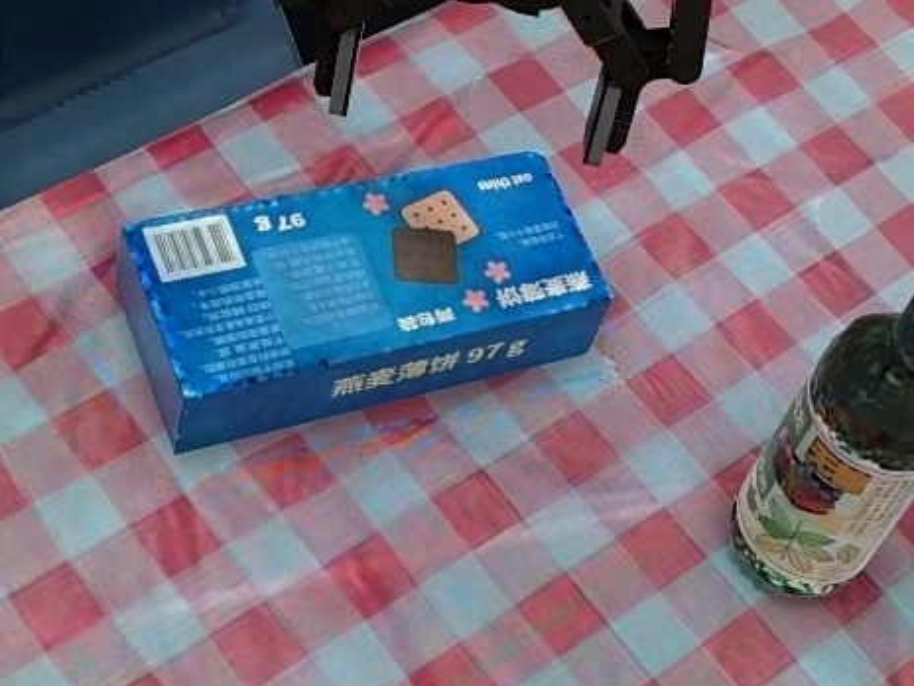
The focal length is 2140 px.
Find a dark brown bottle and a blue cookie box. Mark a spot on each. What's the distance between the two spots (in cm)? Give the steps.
Dark brown bottle: at (826, 460), depth ≈ 89.1 cm
Blue cookie box: at (448, 312), depth ≈ 97.1 cm
Offset in the image plane ≈ 17.0 cm
Depth offset = 97.1 - 89.1 = 8.0 cm
Distance = √(offset in the image plane² + depth offset²) = √(17.0² + 8.0²) = 18.8 cm
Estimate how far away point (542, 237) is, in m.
1.009
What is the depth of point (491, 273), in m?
0.990
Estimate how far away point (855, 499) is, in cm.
89.9
